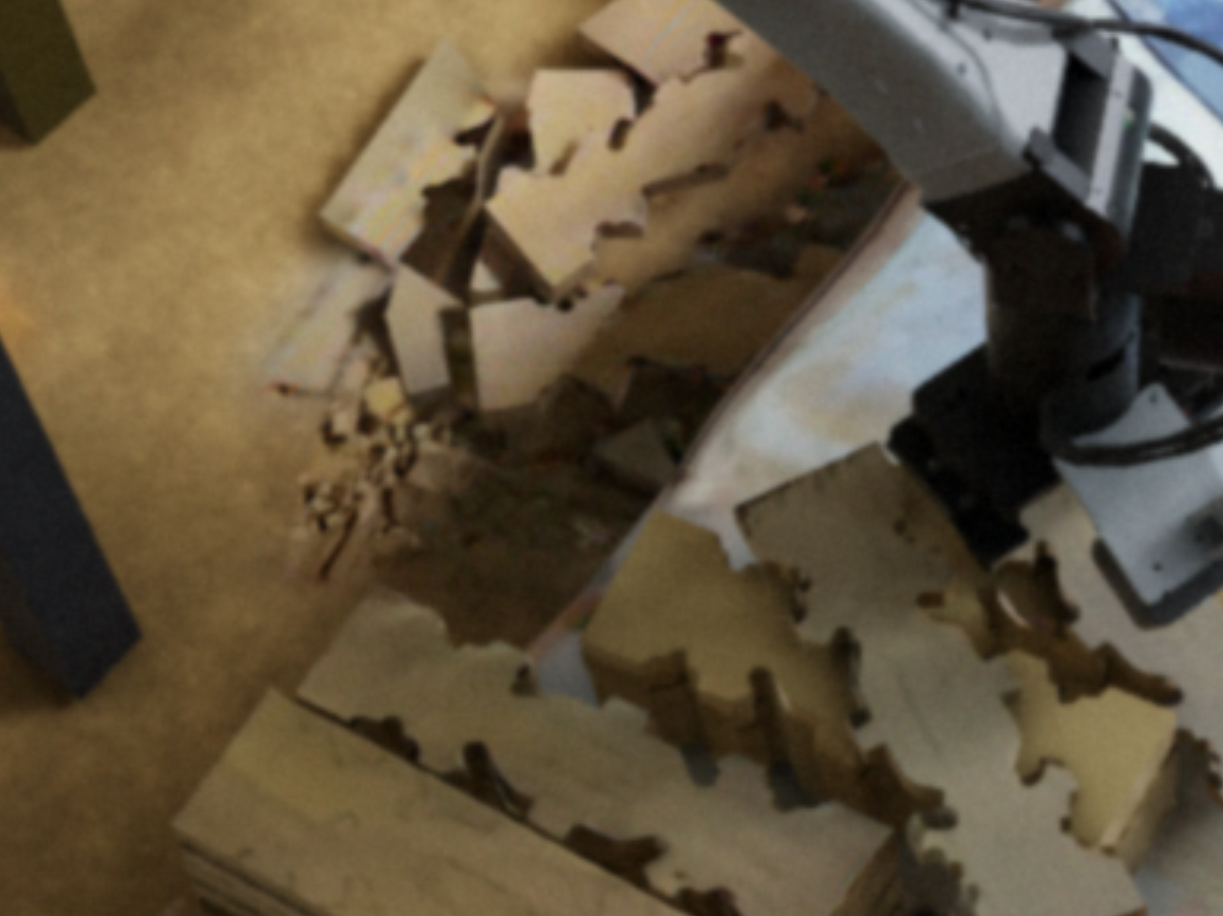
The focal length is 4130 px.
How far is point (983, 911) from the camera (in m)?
1.545
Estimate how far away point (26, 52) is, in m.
2.029
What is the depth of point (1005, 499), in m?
1.557
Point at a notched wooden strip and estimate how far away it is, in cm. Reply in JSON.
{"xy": [815, 860], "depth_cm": 157.2}
